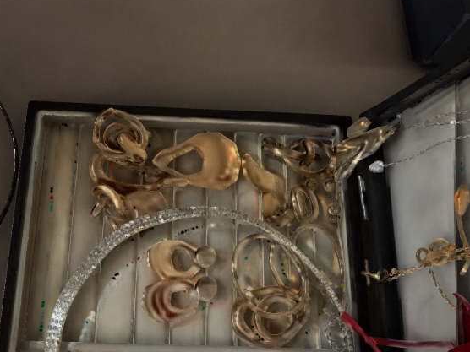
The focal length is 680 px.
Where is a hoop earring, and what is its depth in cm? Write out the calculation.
Location: (303, 272)
Edge pixels: (236, 244), (300, 308)
Size in the image = sqrt((300 - 236)**2 + (308 - 244)**2) = 91 px
Real size ~ 3.8 cm
Distance from the camera = focal length * real size / size in the image = 680 * 3.8 / 91 = 28.4 cm
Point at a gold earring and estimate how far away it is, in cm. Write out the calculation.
Location: (159, 256)
Edge pixels: (147, 259), (216, 259)
Size in the image = 216 - 147 = 69 px
Real size ~ 3.0 cm
Distance from the camera = focal length * real size / size in the image = 680 * 3.0 / 69 = 29.6 cm
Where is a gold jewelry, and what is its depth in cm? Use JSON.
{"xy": [462, 197], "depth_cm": 25.2}
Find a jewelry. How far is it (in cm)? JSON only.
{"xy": [368, 141], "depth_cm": 30.2}
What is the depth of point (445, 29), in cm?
33.6
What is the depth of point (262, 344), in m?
0.282
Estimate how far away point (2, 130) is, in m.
0.332
